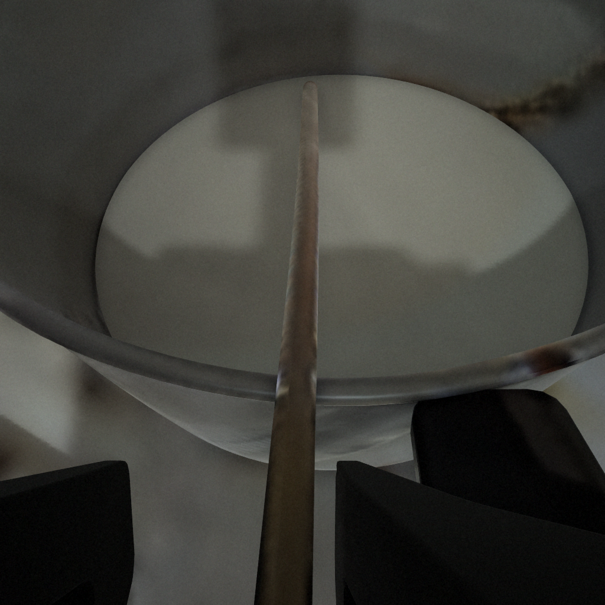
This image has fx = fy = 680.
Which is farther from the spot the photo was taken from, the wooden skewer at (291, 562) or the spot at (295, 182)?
spot at (295, 182)
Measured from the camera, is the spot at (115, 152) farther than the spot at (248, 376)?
yes
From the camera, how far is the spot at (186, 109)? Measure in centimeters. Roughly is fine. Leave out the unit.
24
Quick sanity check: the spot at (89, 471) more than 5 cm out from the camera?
yes
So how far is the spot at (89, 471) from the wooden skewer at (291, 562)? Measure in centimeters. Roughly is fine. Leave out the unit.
2
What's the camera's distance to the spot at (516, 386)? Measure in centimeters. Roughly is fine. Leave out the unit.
11
